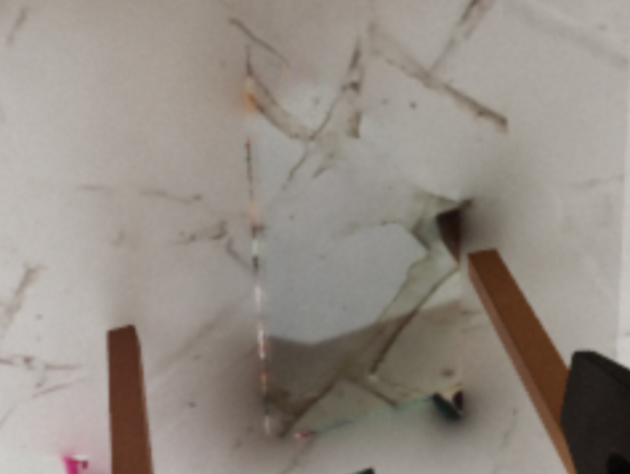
1. Who's closer to the camera, point (240, 121) or point (158, 320)?
Options: point (240, 121) | point (158, 320)
point (240, 121)
2. please estimate depth for point (299, 9)
Options: 178.4 cm | 81.8 cm
81.8 cm
3. Farther one, point (400, 440) or point (221, 177)?
Options: point (221, 177) | point (400, 440)
point (400, 440)
4. how about point (73, 201), is it farther than 160 cm from the camera
Options: Yes | No
No
5. Estimate the camera's range to point (447, 312).
Options: 104.5 cm | 222.2 cm
104.5 cm
